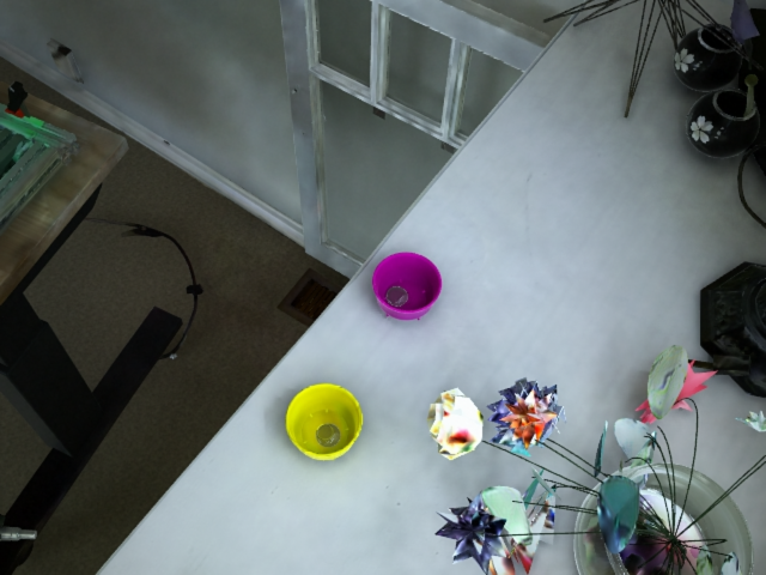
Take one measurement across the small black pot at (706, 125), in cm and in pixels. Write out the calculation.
True size ≈ 6.5 cm
Edges: (715, 91), (742, 151)
Size in pixels = sqrt((742 - 715)^2 + (151 - 91)^2) = 66 px
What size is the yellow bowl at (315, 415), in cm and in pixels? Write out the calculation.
True size ≈ 6.0 cm
Edges: (297, 394), (350, 447)
Size in pixels = sqrt((350 - 297)^2 + (447 - 394)^2) = 75 px
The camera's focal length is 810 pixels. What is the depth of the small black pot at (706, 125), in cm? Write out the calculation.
Depth = focal length * true size / size in pixels = 810 * 6.5 / 66 = 79.8 cm
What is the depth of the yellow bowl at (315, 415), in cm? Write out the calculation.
Depth = focal length * true size / size in pixels = 810 * 6.0 / 75 = 64.8 cm
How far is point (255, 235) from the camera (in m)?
2.030
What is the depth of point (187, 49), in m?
1.700
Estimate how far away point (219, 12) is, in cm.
153.7
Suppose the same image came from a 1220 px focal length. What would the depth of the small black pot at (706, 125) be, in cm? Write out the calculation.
Depth = focal length * true size / size in pixels = 1220 * 6.5 / 66 = 120.2 cm
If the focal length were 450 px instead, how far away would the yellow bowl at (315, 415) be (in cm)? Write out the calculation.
Depth = focal length * true size / size in pixels = 450 * 6.0 / 75 = 36.0 cm
